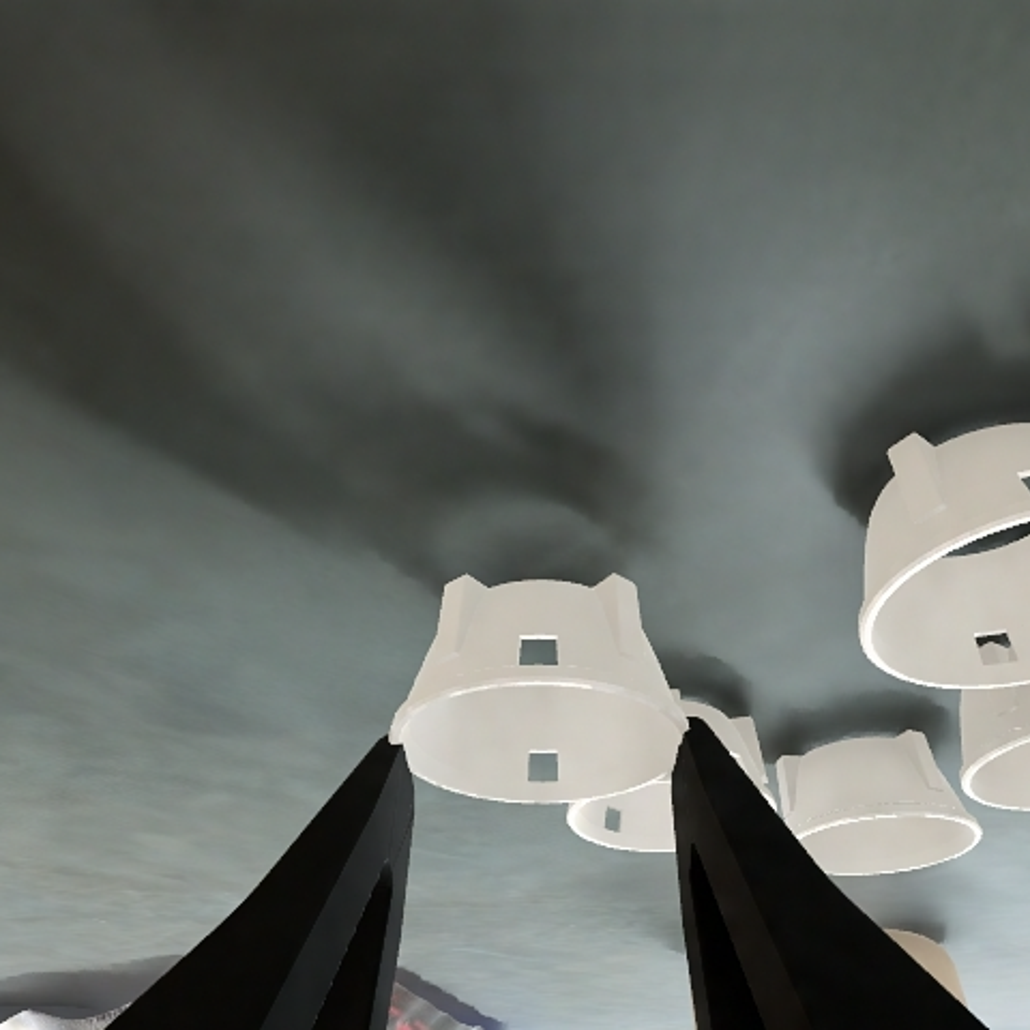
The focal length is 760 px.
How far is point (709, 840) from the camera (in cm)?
8.0
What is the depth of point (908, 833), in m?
0.167
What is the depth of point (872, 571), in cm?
9.2
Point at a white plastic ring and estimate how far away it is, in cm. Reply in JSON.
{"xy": [458, 719], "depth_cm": 11.1}
